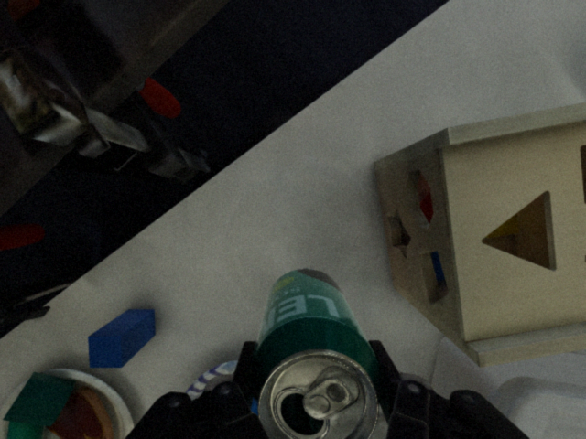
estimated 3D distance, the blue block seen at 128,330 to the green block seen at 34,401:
11.9 centimeters
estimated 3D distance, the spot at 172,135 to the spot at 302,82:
51.8 centimeters
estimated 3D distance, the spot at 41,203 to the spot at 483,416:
140.2 centimeters
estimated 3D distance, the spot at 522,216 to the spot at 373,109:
18.2 centimeters
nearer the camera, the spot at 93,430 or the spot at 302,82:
the spot at 93,430
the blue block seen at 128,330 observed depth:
25.6 centimeters
